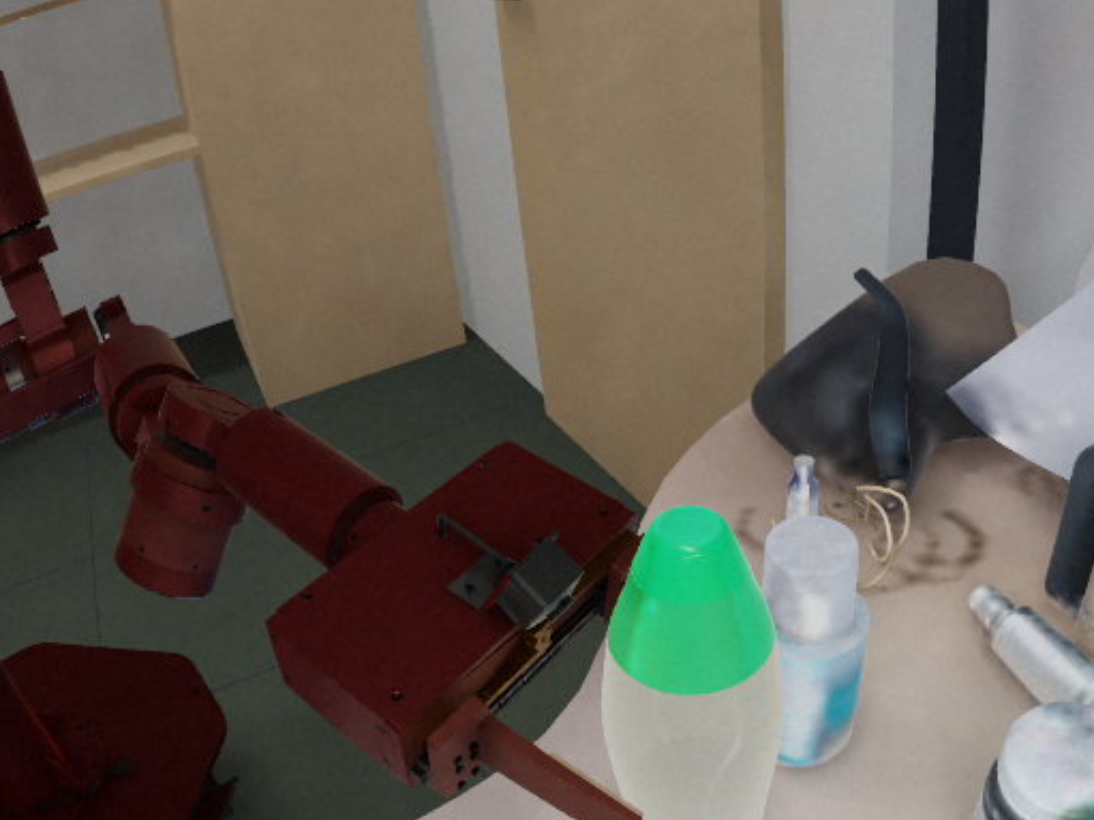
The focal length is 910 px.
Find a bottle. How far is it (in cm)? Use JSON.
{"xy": [656, 701], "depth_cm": 26.5}
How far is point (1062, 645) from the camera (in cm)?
45.3
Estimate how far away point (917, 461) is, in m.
0.613
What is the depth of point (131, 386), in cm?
49.7
